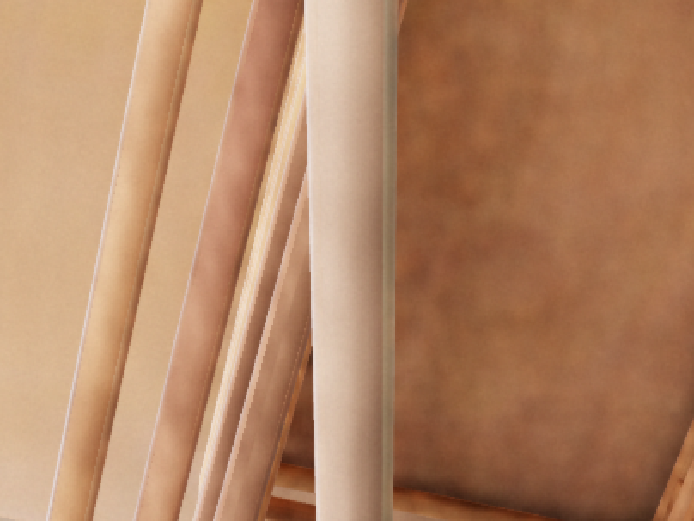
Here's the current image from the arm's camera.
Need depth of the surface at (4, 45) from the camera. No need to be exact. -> 26 centimetres.
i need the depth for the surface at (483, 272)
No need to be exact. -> 29 centimetres.
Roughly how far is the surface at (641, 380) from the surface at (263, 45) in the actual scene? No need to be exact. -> 18 centimetres.
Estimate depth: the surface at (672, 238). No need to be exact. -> 28 centimetres.
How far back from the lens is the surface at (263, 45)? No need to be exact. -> 14 centimetres.
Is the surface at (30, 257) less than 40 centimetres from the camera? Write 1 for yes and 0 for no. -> 1
